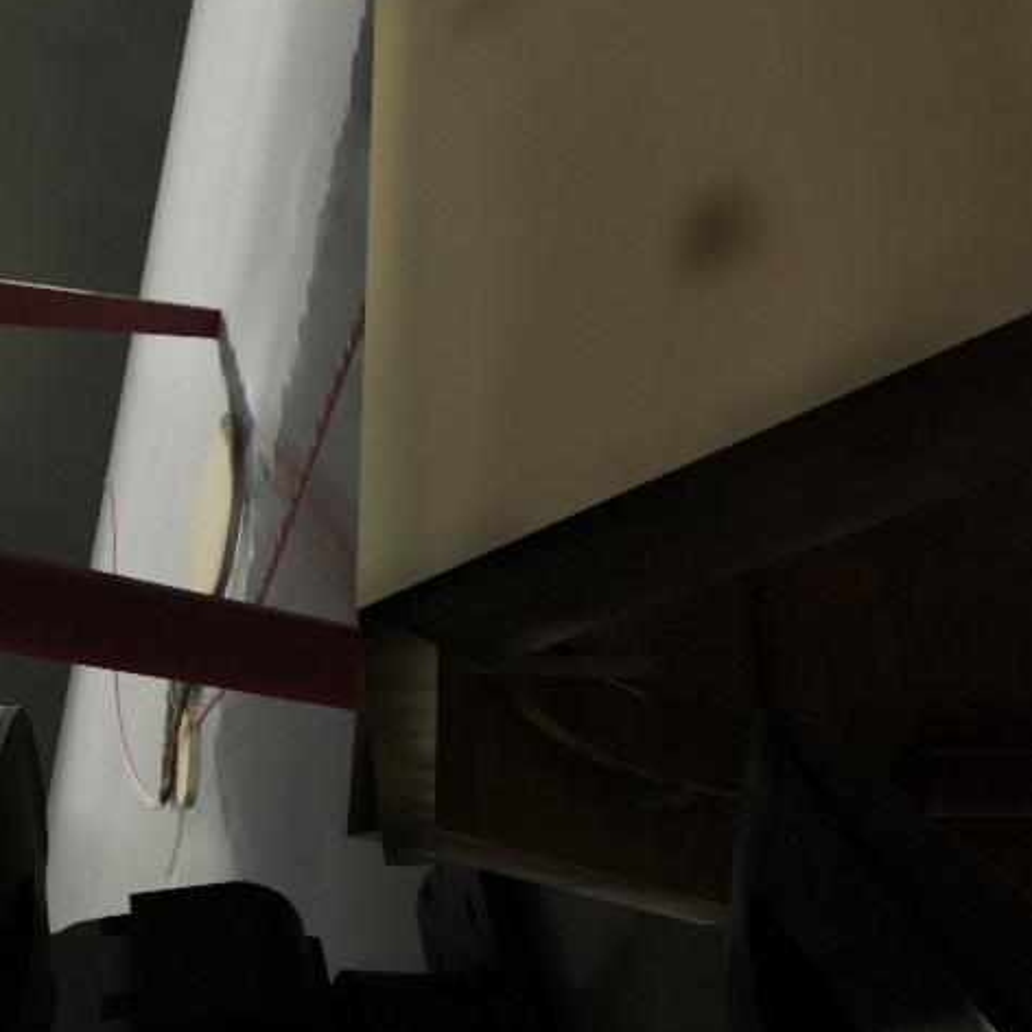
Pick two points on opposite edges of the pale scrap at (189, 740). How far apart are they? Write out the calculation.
True size ≈ 11.7 cm
Opposite edges: (189, 693), (189, 808)
Size in pixels = 808 - 693 = 115 px
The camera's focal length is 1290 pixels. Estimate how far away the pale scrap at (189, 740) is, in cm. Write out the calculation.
Depth = focal length · true size / size in pixels = 1290 · 11.7 / 115 = 131.2 cm
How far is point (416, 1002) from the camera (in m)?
0.483
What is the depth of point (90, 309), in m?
1.418
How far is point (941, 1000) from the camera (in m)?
0.062
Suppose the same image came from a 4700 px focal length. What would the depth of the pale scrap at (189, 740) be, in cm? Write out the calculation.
Depth = focal length · true size / size in pixels = 4700 · 11.7 / 115 = 478.2 cm
